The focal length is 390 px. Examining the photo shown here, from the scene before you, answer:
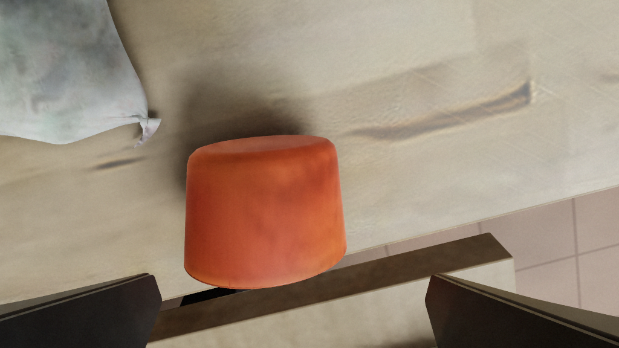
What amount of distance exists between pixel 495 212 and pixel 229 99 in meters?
0.157

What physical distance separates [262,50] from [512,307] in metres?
0.155

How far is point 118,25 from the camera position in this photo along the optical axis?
0.179 m

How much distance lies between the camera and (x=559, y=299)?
135.4 cm

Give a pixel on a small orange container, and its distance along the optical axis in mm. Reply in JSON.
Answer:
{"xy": [288, 193], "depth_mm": 142}

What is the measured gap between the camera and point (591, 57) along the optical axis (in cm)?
19.0

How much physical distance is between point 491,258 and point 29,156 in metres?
0.305

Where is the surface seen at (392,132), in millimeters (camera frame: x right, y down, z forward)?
(42, -22, 200)

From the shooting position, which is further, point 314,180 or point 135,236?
point 135,236

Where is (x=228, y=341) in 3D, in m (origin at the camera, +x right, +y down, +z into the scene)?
(-0.064, 0.133, 0.310)

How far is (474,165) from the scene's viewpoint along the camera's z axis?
0.208m

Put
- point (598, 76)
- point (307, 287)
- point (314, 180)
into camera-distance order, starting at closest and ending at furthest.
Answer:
point (314, 180)
point (598, 76)
point (307, 287)

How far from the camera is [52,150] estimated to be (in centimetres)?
19.9

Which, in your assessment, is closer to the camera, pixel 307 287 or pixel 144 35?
pixel 144 35

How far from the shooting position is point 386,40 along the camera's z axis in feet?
0.606

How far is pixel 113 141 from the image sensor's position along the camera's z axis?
0.198 metres

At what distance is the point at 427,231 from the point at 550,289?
1.400 metres

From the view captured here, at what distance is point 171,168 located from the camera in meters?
0.204
